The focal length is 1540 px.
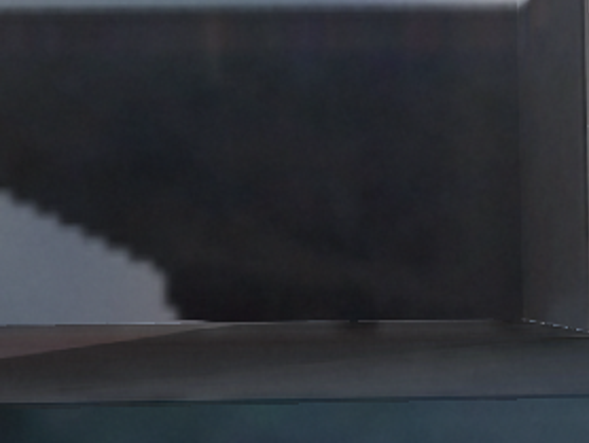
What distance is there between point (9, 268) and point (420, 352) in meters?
0.120

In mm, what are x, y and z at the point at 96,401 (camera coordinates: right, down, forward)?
(-21, 19, 164)

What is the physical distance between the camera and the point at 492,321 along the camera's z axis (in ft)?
1.102

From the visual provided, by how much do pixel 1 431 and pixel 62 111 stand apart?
0.172m

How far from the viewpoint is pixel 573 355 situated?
0.229 meters

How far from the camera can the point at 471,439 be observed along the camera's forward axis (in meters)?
0.167

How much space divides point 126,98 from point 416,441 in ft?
0.580

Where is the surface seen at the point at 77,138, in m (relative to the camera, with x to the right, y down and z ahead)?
(-0.046, -0.018, 0.328)

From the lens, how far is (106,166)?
328 millimetres

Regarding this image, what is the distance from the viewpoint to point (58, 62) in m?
0.328

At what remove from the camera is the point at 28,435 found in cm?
16.3

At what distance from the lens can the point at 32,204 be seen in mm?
327

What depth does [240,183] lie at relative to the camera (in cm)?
33.1

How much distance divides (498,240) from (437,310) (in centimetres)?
2.0

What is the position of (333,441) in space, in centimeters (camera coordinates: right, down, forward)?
(0.4, 2.3, 16.6)

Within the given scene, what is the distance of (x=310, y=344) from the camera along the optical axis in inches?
10.23
